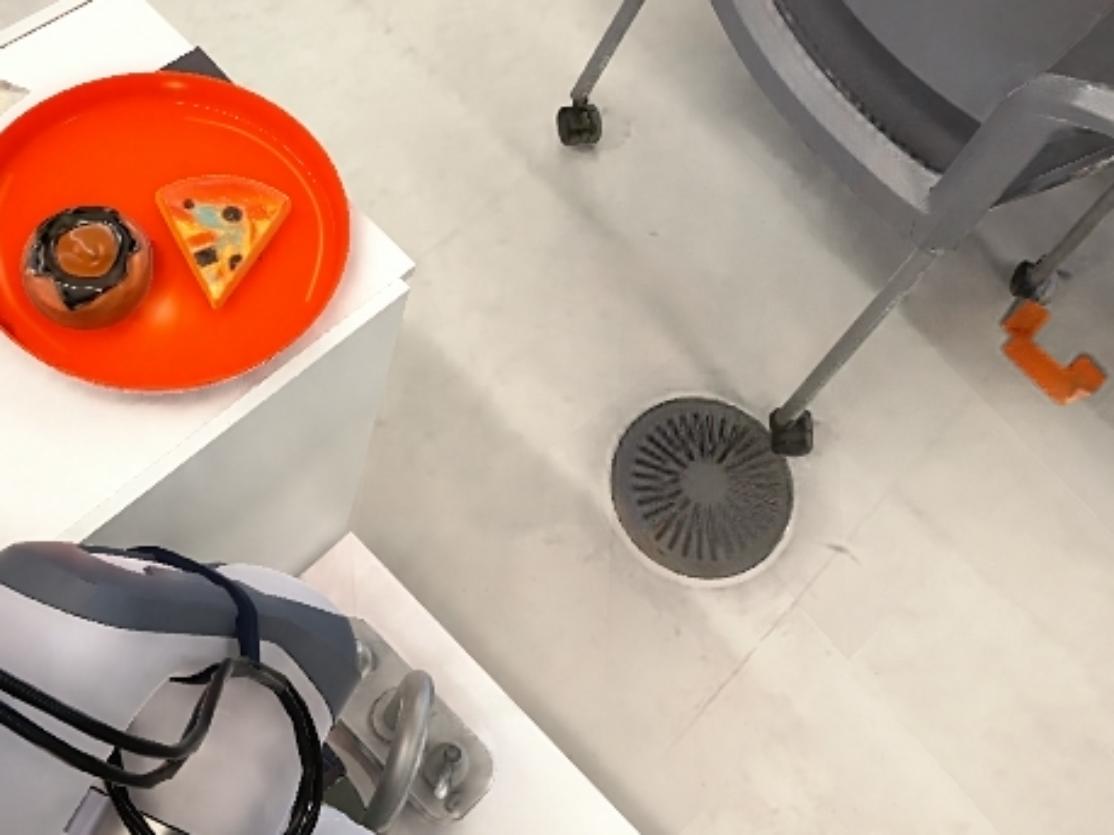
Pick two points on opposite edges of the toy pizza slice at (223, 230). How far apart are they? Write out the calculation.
Physical size ≈ 5.8 cm
Edge pixels: (182, 253), (286, 196)
Size in pixels = √((286 - 182)² + (253 - 196)²) = 119 px
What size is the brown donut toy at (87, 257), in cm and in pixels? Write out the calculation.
Physical size ≈ 5.9 cm
Edge pixels: (87, 206), (87, 329)
Size in pixels = 329 - 206 = 123 px
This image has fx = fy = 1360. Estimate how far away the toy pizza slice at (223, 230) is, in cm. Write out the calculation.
Depth = focal length × physical size / size in pixels = 1360 × 5.8 / 119 = 66.3 cm
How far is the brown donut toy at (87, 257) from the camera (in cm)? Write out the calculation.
Depth = focal length × physical size / size in pixels = 1360 × 5.9 / 123 = 65.2 cm
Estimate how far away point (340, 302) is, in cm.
69.2
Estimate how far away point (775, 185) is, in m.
1.861
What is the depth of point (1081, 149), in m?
1.379
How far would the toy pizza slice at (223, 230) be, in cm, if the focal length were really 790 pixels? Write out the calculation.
Depth = focal length × physical size / size in pixels = 790 × 5.8 / 119 = 38.5 cm
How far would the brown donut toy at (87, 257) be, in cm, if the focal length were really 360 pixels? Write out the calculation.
Depth = focal length × physical size / size in pixels = 360 × 5.9 / 123 = 17.3 cm
